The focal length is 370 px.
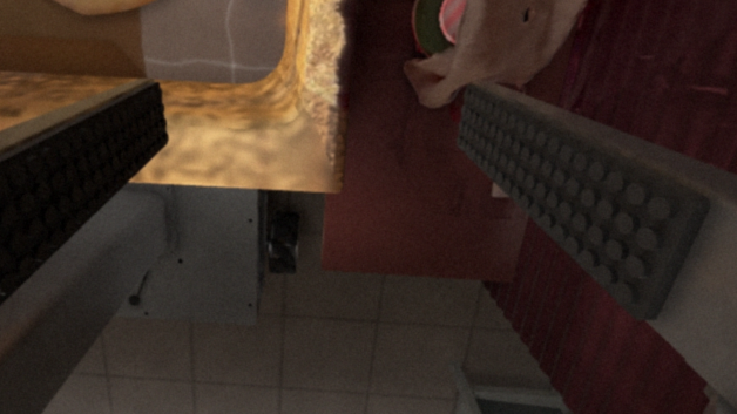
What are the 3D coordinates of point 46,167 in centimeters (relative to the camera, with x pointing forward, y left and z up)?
(5.5, 5.7, 0.7)

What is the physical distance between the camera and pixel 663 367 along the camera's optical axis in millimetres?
332

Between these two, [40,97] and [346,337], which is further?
[346,337]

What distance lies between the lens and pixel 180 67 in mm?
290

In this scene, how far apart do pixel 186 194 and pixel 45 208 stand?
0.80m

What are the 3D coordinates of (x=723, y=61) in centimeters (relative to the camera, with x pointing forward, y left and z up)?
(28.0, -22.5, 10.0)

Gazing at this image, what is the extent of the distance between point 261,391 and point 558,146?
1621mm

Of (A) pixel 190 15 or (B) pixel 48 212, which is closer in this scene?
(B) pixel 48 212

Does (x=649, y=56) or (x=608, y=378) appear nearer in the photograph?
(x=649, y=56)

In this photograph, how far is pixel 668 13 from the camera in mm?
312

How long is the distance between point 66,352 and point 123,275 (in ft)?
0.53

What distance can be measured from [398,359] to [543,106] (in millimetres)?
1489

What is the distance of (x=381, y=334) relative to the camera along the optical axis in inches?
55.76

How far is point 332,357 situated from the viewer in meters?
1.43

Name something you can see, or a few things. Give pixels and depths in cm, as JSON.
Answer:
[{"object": "rusty sink basin", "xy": [308, 148], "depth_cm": 23.6}]

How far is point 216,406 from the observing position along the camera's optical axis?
1469 mm

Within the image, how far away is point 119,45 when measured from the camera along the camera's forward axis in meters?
0.27

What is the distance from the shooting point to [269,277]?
1259 mm
